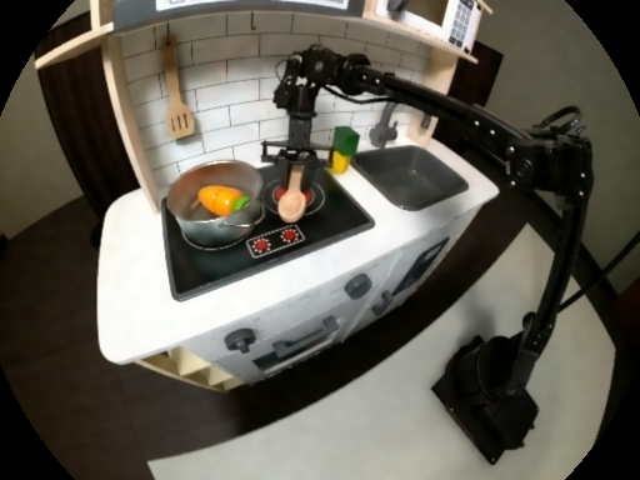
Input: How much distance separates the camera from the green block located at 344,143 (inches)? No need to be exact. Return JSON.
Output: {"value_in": 13}
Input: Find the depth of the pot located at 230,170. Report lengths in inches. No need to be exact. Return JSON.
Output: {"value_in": 12}
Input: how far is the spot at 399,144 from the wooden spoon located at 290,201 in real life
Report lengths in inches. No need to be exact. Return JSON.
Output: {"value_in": 14}
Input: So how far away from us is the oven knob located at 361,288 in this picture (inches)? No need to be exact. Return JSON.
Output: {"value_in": 13}
